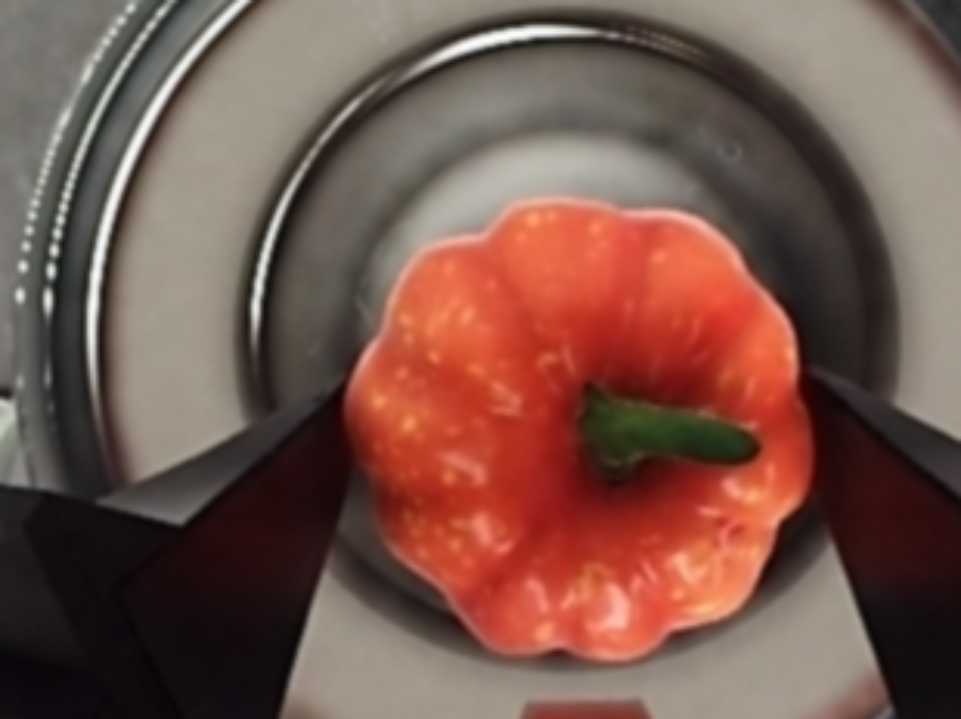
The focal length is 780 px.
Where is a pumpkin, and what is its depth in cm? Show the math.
Position in the image: (547, 454)
Endpoints: (378, 529), (789, 324)
Span in the image = √((789 - 378)² + (529 - 324)²) = 459 px
Actual span ≈ 7.0 cm
Depth = focal length · actual span / span in the image = 780 · 7.0 / 459 = 11.9 cm
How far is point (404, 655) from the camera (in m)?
0.19
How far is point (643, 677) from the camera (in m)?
0.20
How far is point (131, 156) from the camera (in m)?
0.15
